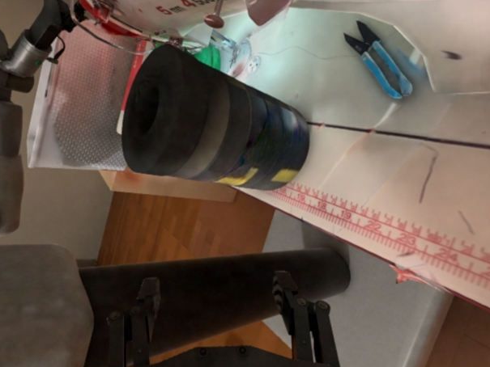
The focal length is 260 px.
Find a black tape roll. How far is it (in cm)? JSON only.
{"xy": [185, 132], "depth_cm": 19.2}
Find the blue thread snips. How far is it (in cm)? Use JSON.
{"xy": [372, 37], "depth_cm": 25.2}
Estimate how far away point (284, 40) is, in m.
0.34
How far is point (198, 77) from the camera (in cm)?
19.7
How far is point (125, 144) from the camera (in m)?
0.25
